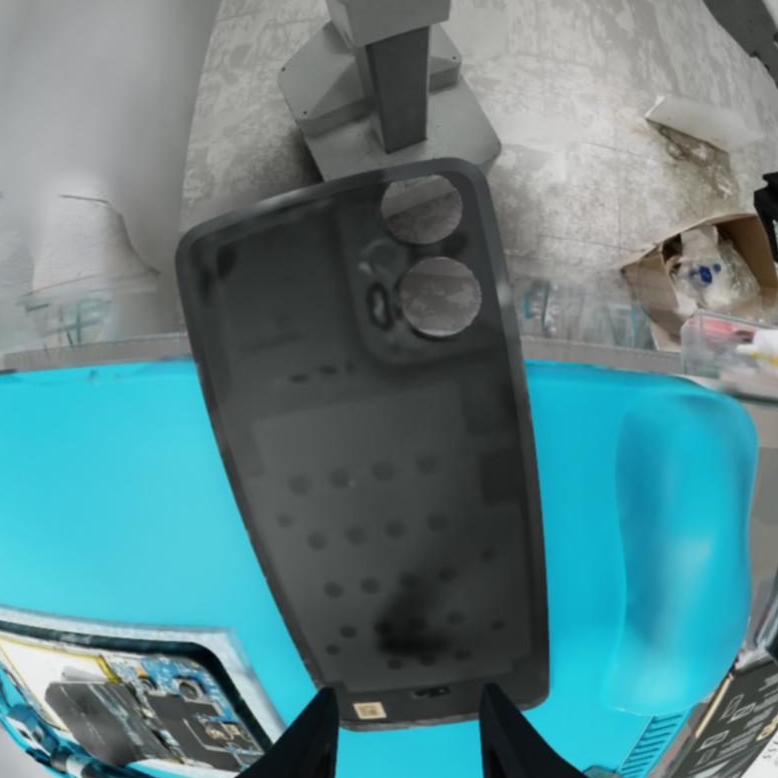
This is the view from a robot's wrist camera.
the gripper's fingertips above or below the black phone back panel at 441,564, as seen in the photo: Below.
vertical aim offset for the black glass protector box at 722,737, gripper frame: 9 cm down.
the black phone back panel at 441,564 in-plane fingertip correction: 1 cm right, 3 cm up.
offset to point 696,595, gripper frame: 8 cm right, 2 cm up, 1 cm forward.
